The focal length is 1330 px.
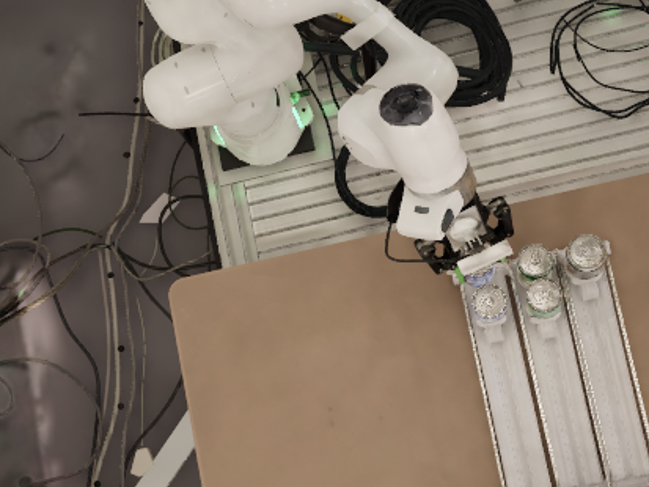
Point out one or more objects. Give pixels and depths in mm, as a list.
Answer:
- green can (535, 266): 2002 mm
- white can rack (575, 479): 2065 mm

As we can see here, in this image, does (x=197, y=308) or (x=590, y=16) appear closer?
(x=197, y=308)

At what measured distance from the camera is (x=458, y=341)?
213.6 cm

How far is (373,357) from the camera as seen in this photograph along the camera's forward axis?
2150mm

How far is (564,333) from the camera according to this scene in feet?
6.908

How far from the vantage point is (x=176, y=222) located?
3176 mm

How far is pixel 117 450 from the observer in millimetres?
3097

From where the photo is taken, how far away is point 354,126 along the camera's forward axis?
174.6 centimetres

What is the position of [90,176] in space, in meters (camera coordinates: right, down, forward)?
(-0.573, -0.163, 3.227)

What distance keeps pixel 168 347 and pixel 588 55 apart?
1.276m

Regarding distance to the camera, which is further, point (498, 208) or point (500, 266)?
point (500, 266)

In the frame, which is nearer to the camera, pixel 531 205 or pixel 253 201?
pixel 531 205

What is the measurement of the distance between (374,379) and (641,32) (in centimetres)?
77.1

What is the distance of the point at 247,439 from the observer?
215.4 cm

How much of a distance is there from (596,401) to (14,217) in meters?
1.679

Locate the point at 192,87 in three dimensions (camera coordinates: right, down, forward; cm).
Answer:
(-19.9, -23.6, 199.3)

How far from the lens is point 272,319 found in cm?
218.3

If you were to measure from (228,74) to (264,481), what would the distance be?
65.4 centimetres
